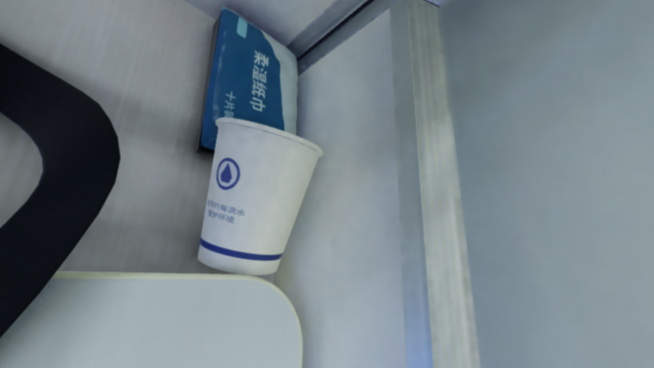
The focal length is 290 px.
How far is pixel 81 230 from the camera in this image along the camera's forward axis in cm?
11.4

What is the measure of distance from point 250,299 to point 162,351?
4.6 cm

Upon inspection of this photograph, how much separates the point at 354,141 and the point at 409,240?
3.60 inches

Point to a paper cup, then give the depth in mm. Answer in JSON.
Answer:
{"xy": [240, 198], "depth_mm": 178}

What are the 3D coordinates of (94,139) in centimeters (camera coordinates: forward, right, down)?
(13.6, -9.7, -1.8)

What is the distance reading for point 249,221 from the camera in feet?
0.59

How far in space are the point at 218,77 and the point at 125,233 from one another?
126 millimetres

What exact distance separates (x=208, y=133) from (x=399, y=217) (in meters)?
0.15

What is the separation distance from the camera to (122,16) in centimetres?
22.9

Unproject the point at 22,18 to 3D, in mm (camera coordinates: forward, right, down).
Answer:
(193, -174, -95)

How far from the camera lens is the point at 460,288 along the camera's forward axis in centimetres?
14.5

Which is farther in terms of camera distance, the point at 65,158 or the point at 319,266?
the point at 319,266

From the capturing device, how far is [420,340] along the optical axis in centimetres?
14.5

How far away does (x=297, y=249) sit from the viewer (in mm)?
243

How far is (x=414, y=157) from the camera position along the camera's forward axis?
177 mm

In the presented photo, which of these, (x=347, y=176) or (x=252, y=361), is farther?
(x=347, y=176)

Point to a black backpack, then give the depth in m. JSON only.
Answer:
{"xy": [16, 268], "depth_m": 0.103}

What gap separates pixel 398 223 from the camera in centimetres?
17.5

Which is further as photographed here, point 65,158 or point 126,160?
point 126,160
